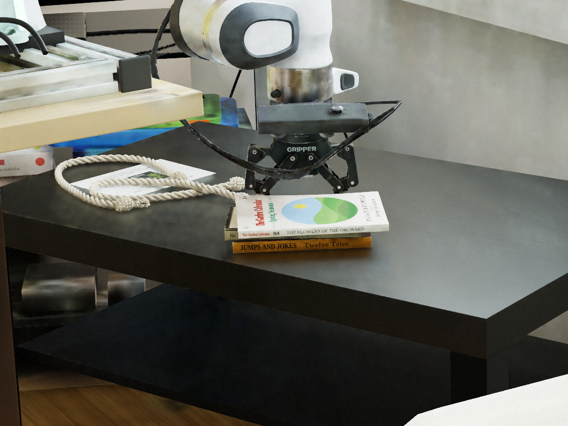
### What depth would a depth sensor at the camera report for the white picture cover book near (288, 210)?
234 centimetres.

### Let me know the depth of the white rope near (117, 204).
251 centimetres.

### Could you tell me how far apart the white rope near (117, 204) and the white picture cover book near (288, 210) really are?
30 centimetres.

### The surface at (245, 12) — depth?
226 centimetres.

